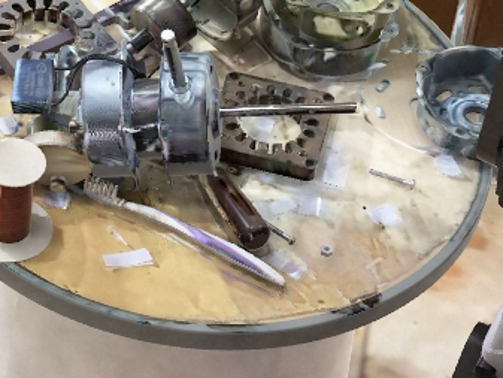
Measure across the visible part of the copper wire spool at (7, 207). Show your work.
Real span ≈ 8.0 cm
Edges: (7, 137), (7, 262)
Span in the image = 262 - 137 = 125 px
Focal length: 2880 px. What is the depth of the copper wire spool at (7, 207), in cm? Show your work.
Distance = focal length × real span / span in the image = 2880 × 8.0 / 125 = 184.3 cm
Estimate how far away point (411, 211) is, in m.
1.874
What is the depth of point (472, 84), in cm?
196.5
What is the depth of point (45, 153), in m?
1.837
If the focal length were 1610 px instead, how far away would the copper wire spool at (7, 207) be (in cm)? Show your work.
Distance = focal length × real span / span in the image = 1610 × 8.0 / 125 = 103.0 cm
